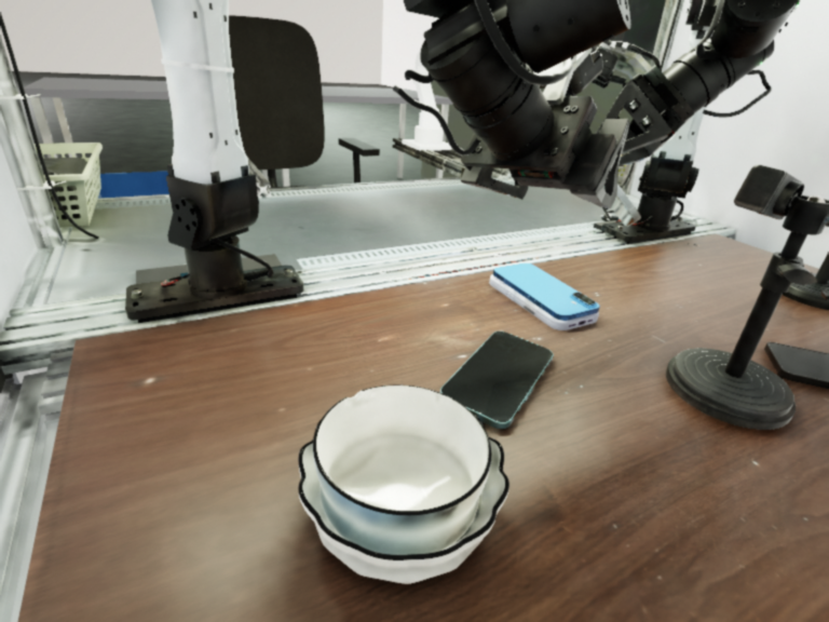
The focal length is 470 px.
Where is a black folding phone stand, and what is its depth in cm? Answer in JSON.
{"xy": [784, 363], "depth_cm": 51.8}
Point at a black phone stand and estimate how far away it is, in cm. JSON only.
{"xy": [708, 378], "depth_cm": 46.2}
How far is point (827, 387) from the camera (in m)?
0.49
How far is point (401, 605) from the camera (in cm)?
27.5
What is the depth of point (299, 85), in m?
1.94
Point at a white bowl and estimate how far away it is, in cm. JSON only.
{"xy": [381, 448], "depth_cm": 35.9}
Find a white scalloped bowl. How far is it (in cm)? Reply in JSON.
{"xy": [425, 564], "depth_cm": 25.8}
